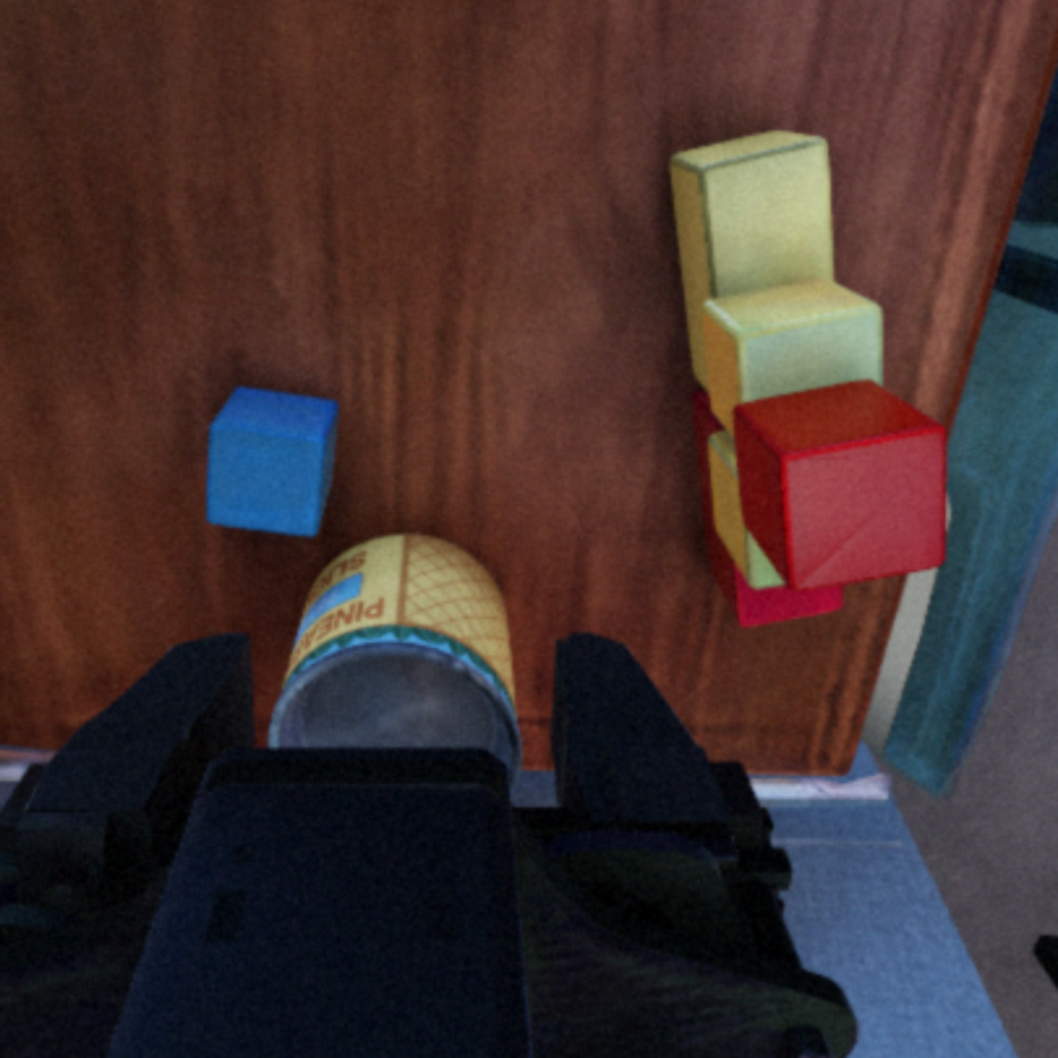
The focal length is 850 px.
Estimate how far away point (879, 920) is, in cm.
41.5
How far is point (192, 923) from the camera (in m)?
0.063
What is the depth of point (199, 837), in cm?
7.0
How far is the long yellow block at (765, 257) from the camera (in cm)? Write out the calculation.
Real size: about 3.6 cm
Endpoints: (681, 267), (833, 250)
Size in pixels = sqrt((833 - 681)^2 + (267 - 250)^2) = 153 px
Depth = focal length * real size / size in pixels = 850 * 3.6 / 153 = 20.0 cm
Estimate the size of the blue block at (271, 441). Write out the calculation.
Real size: about 3.9 cm
Endpoints: (261, 530), (278, 392)
Size in pixels = sqrt((278 - 261)^2 + (530 - 392)^2) = 139 px
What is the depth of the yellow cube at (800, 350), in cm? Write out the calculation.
Real size: about 3.7 cm
Endpoints: (708, 371), (882, 333)
Size in pixels = sqrt((882 - 708)^2 + (371 - 333)^2) = 178 px
Depth = focal length * real size / size in pixels = 850 * 3.7 / 178 = 17.7 cm
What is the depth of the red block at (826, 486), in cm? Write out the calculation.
Real size: about 4.0 cm
Endpoints: (739, 502), (945, 465)
Size in pixels = sqrt((945 - 739)^2 + (502 - 465)^2) = 209 px
Depth = focal length * real size / size in pixels = 850 * 4.0 / 209 = 16.3 cm
